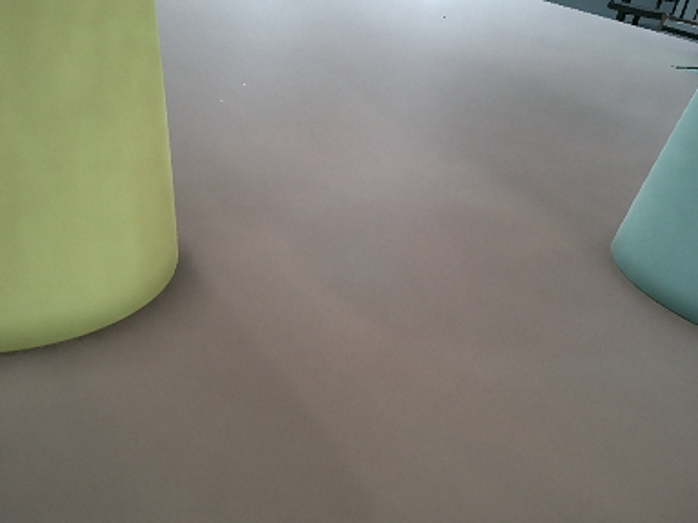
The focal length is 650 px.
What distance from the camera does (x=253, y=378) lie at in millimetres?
124

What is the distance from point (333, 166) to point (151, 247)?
107 mm

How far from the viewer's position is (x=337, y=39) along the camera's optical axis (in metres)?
0.451

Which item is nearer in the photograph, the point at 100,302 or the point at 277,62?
the point at 100,302

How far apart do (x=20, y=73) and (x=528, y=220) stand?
0.526ft

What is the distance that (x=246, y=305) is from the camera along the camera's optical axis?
0.145 metres

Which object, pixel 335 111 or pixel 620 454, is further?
pixel 335 111

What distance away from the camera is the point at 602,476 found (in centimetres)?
11.6

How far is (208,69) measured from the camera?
0.320 m

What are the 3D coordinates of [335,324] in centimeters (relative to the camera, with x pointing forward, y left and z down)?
(14.4, 0.3, 1.4)

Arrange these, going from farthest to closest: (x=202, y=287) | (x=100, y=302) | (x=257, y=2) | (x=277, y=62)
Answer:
1. (x=257, y=2)
2. (x=277, y=62)
3. (x=202, y=287)
4. (x=100, y=302)

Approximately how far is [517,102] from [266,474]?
0.313 m

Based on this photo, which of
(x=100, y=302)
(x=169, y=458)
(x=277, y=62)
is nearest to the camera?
(x=169, y=458)

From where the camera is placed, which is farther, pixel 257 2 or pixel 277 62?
pixel 257 2

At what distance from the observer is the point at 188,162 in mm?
212

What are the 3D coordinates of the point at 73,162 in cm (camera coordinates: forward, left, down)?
(11.2, 4.8, -1.7)

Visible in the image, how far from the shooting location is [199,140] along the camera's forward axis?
0.231m

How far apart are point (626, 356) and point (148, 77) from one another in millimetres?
122

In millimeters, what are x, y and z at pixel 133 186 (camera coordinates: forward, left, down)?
(125, 42, -15)

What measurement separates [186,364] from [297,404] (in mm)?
23

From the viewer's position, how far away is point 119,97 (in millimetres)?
116

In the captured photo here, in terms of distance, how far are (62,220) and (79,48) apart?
0.030 metres

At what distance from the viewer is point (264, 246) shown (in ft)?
0.560
